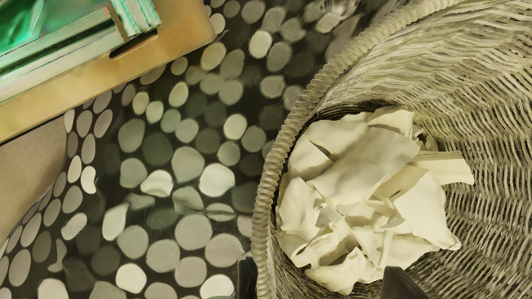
Measure the sideways offset of the crumpled cream cloth near (373, 200) from the jaws. No need to be exact.
0.09 m right.
From the tips of the fingers, how far forward along the approach axis is pixel (108, 171)? No need to be exact.
About 0.36 m along the axis.
Horizontal and vertical move so the jaws point at pixel (282, 295)? No need to be exact.
Approximately 0.00 m left and 0.05 m down.
How far laterally do the gripper fingers have to travel to be aligned with pixel (108, 171)? No need to be exact.
0.21 m left, roughly.
In which direction and by how much should the end effector translate sideways to align with pixel (239, 215)? No need to be exact.
Just about 0.04 m left.
